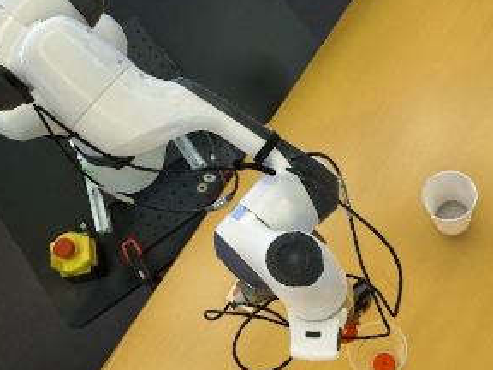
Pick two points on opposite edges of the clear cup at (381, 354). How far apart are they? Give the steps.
True size ≈ 9.5 cm
Edges: (354, 369), (407, 341)
Apparent size = √((407 - 354)² + (369 - 341)²) = 60 px
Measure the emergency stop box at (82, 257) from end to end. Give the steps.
True size ≈ 10.2 cm
Edges: (51, 260), (105, 255)
Apparent size = √((105 - 51)² + (260 - 255)²) = 54 px
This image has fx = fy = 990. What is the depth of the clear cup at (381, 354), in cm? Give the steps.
Depth = focal length × true size / apparent size = 990 × 9.5 / 60 = 156.8 cm
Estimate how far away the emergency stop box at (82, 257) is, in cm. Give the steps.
Depth = focal length × true size / apparent size = 990 × 10.2 / 54 = 187.0 cm
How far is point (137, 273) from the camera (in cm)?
183.7
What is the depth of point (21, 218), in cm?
196.1
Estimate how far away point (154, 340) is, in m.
1.739
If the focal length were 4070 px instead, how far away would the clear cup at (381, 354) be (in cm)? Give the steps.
Depth = focal length × true size / apparent size = 4070 × 9.5 / 60 = 644.4 cm
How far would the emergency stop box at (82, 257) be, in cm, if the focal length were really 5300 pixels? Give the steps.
Depth = focal length × true size / apparent size = 5300 × 10.2 / 54 = 1001.1 cm
